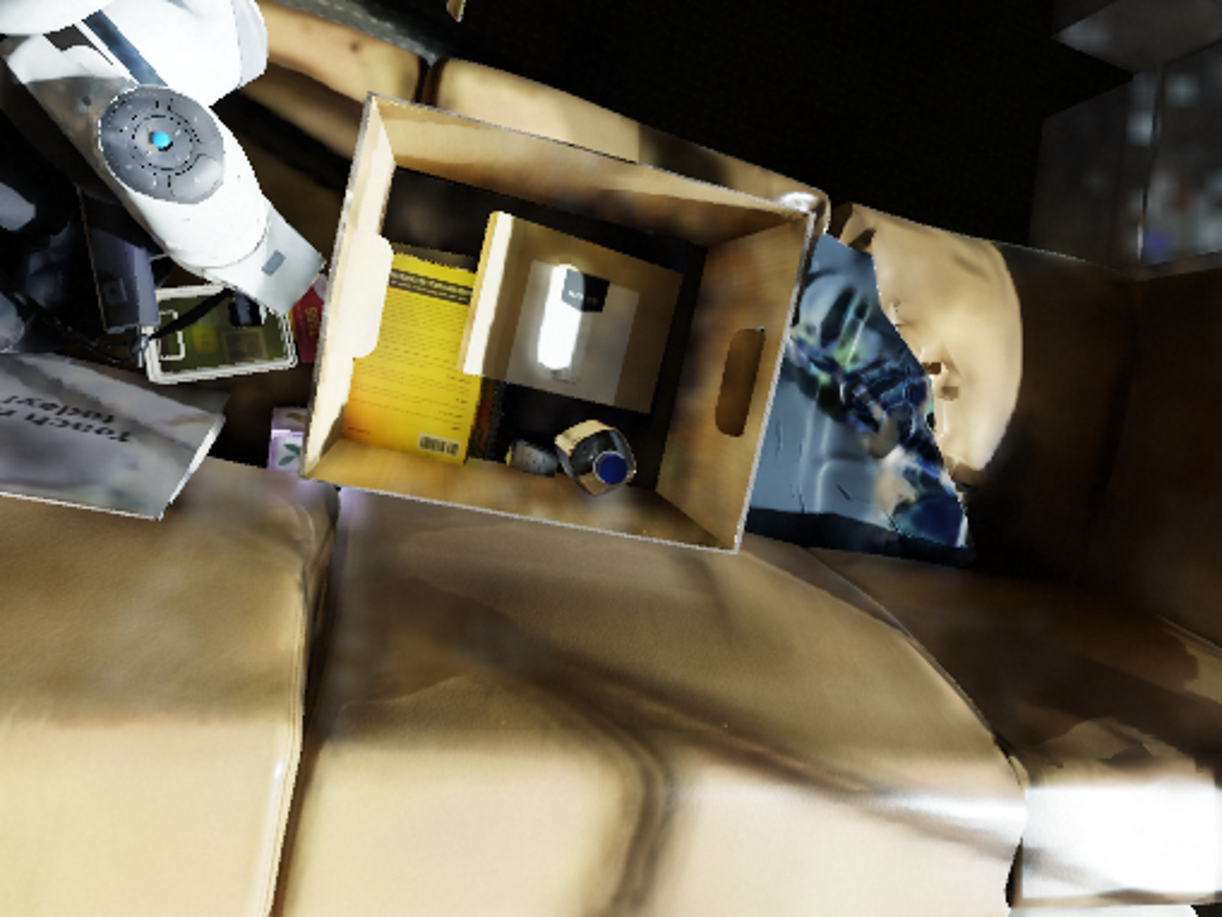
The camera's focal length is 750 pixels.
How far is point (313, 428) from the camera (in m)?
0.613
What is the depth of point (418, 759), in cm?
47.3
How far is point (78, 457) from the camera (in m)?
0.570
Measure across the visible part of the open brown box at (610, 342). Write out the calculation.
True size ≈ 40.2 cm
Edge pixels: (326, 283), (777, 378)
Size in the image = sqrt((777 - 326)^2 + (378 - 283)^2) = 461 px
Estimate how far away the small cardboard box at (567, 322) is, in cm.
78.0
